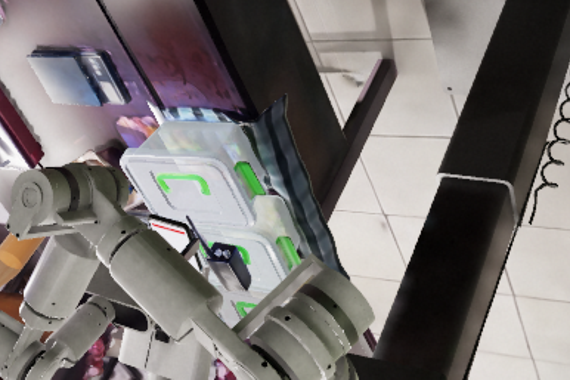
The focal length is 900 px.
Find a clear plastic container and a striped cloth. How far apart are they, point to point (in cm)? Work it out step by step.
Clear plastic container: pixel (231, 138), depth: about 164.1 cm
Striped cloth: pixel (282, 138), depth: about 173.5 cm
Difference across the image: about 9.0 cm
Depth difference = 173.5 - 164.1 = 9.4 cm
Total distance = sqrt(difference across the image^2 + depth difference^2) = sqrt(9.0^2 + 9.4^2) = 13.0 cm
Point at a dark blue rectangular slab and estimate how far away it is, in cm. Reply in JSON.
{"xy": [71, 73], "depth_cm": 173.9}
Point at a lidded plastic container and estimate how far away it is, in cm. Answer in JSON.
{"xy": [172, 175], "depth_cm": 166.5}
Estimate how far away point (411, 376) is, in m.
1.213
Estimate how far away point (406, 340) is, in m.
1.362
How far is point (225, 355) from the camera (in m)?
0.980
